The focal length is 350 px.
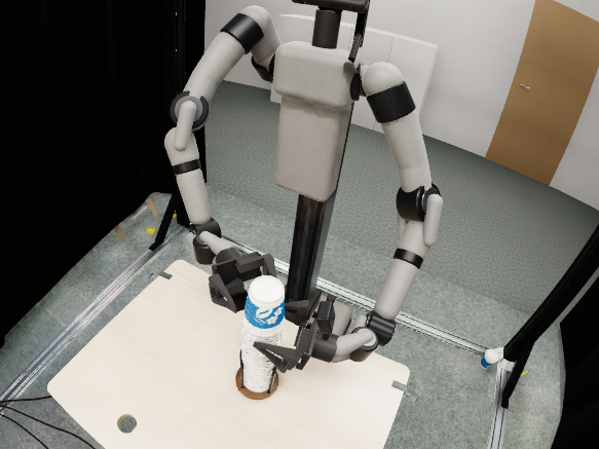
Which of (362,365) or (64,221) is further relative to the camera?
(64,221)

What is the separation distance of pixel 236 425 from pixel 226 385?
11.0 cm

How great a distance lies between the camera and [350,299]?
183.3 cm

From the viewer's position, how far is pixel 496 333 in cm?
173.5

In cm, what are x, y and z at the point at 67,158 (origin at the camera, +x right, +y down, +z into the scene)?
(-119.7, -34.4, 149.1)

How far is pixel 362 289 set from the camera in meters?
1.920

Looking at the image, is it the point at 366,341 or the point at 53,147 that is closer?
the point at 366,341

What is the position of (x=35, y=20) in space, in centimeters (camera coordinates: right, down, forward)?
(-111.2, -87.2, 98.4)

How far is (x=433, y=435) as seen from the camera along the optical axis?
1264 millimetres

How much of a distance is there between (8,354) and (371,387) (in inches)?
67.92

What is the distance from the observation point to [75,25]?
1.206 metres

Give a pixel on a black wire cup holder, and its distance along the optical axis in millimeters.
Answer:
[253, 394], 758 millimeters

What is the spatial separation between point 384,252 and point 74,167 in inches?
75.48

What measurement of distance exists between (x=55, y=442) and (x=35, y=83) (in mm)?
1554

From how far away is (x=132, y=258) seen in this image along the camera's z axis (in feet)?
6.177

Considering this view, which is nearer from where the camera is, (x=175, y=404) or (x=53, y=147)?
(x=175, y=404)

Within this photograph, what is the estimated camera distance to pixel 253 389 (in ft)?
2.499

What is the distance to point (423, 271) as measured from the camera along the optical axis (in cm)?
208.3
